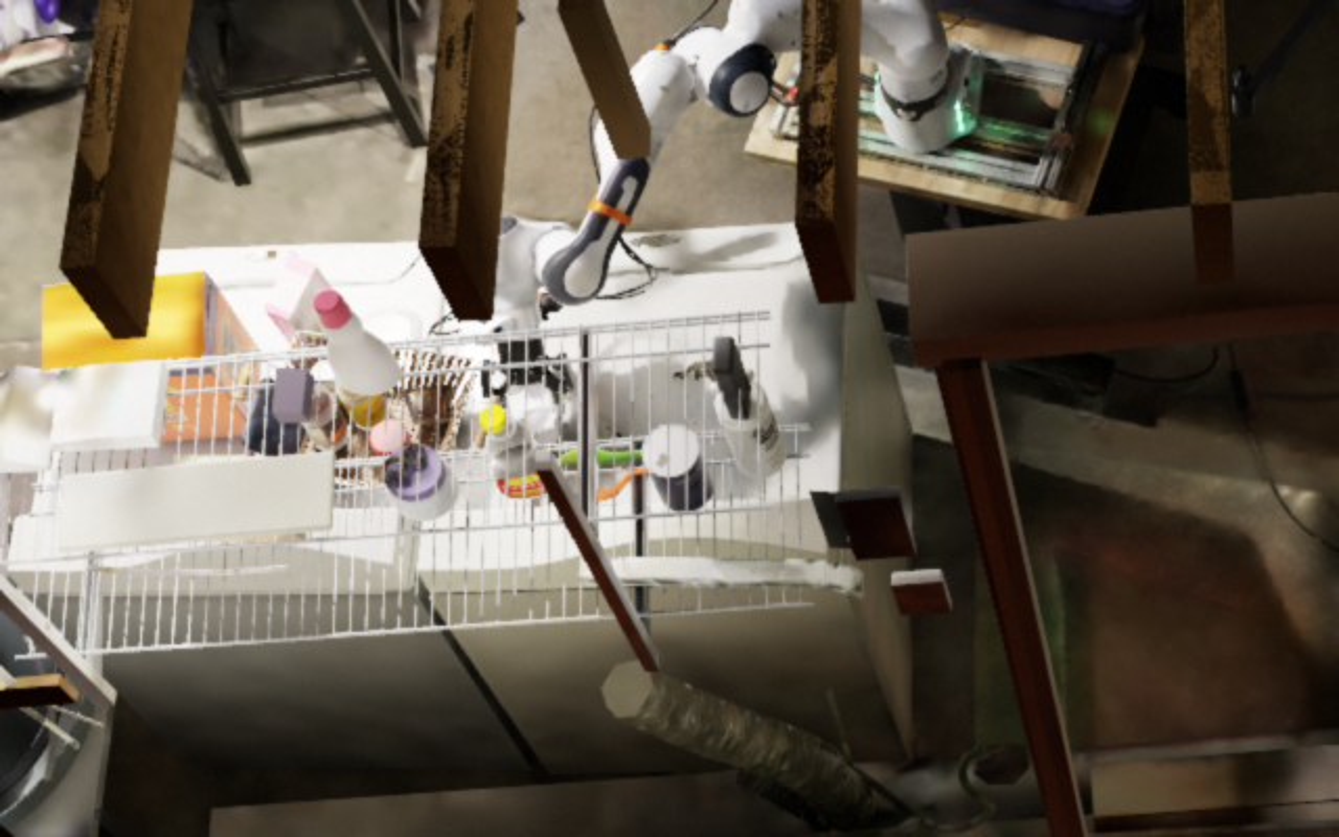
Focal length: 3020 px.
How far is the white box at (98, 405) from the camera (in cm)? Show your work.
Actual size ≈ 16.3 cm
Endpoints: (54, 408), (165, 403)
Size in the image = √((165 − 54)² + (408 − 403)²) = 111 px
Depth = focal length × actual size / size in the image = 3020 × 16.3 / 111 = 443.5 cm
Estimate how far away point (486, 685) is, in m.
5.371
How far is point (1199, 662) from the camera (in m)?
5.552
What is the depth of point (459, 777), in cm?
573.3
